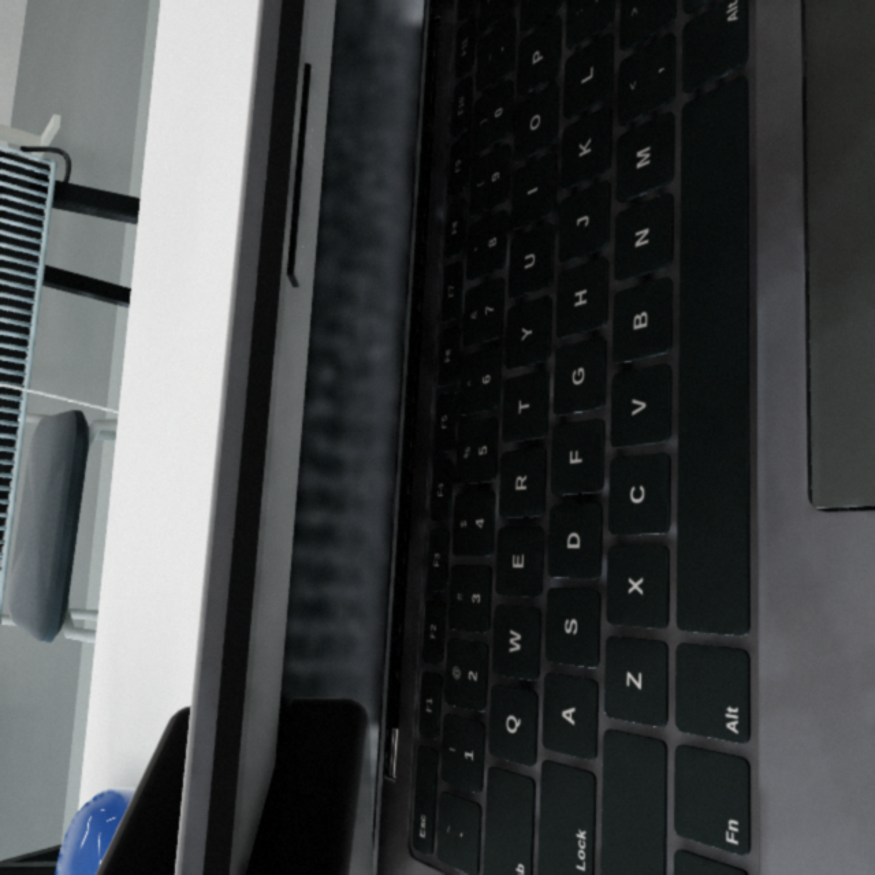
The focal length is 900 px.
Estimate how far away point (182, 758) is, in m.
0.070
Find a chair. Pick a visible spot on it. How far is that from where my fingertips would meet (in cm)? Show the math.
Where the fingertips would meet: at (278, 788), depth ≈ 8.2 cm
Chair: at (66, 472), depth ≈ 188.7 cm
Forward = object depth - fingertip depth = 188.7 - 8.2 = 180.5 cm
Right of the fingertips ≈ -76.1 cm
Down from the fingertips ≈ 4.1 cm
Distance = √(forward² + right² + down²) = √(180.5² + (-76.1)² + 4.1²) = 195.9 cm
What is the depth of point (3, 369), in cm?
127.3
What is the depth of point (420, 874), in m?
0.230
